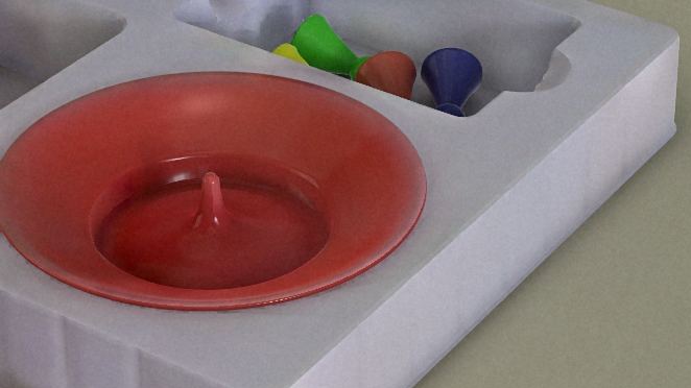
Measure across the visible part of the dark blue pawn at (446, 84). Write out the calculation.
Real size ≈ 1.7 cm
Edge pixels: (436, 105), (463, 50)
Size in the image = √((463 - 436)² + (105 - 50)²) = 61 px
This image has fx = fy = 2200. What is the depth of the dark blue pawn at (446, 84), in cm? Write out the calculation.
Distance = focal length × real size / size in the image = 2200 × 1.7 / 61 = 61.3 cm
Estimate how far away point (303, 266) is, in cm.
50.8
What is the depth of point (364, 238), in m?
0.511
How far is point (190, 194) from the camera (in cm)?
54.3
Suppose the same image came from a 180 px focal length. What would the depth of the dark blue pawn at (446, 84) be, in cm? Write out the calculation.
Distance = focal length × real size / size in the image = 180 × 1.7 / 61 = 5.0 cm
